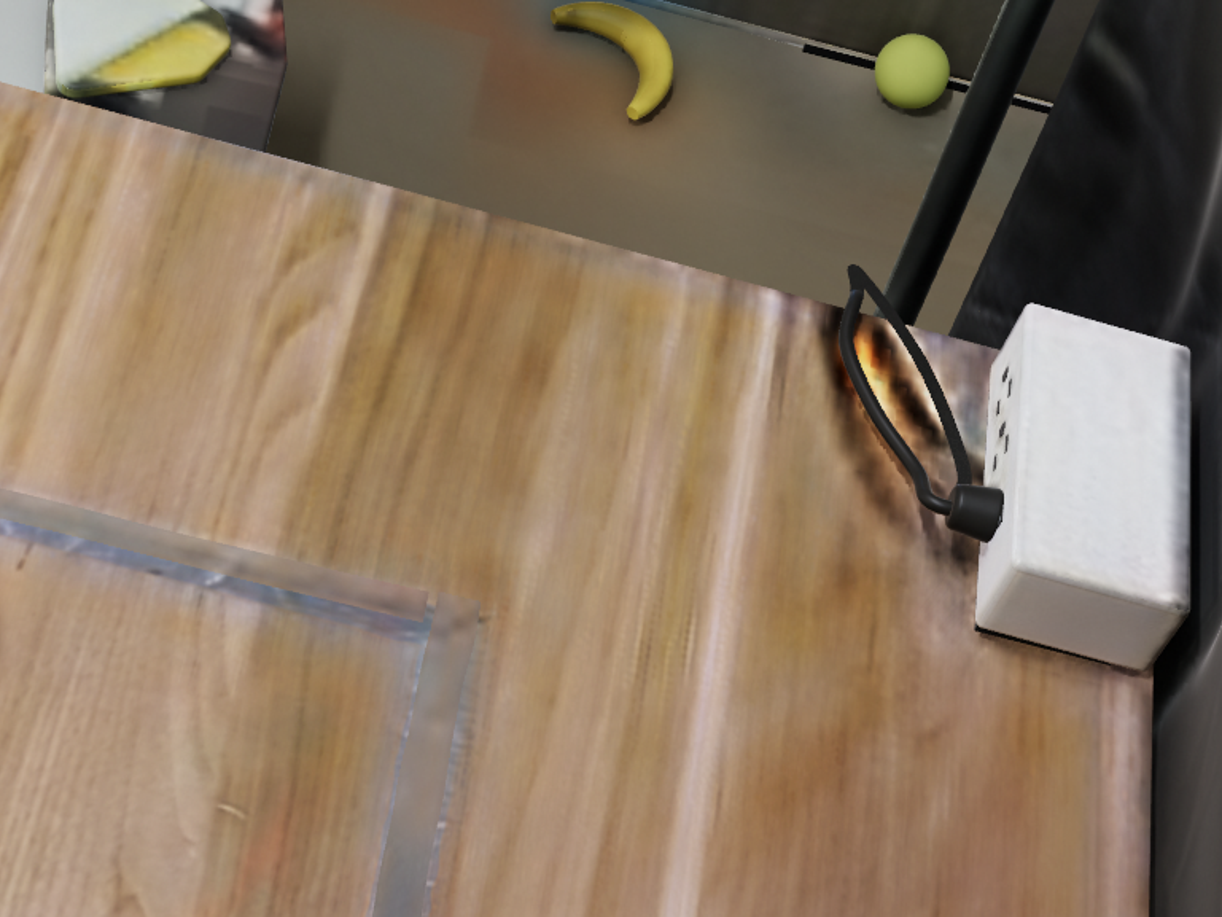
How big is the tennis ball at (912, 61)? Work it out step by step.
True size ≈ 6.5 cm
Edge pixels: (912, 33), (912, 107)
Apparent size = 107 - 33 = 74 px
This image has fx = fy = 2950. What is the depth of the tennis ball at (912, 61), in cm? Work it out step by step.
Depth = focal length · true size / apparent size = 2950 · 6.5 / 74 = 259.1 cm
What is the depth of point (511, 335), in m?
1.202
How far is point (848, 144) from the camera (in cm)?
260.3
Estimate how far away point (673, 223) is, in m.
2.500
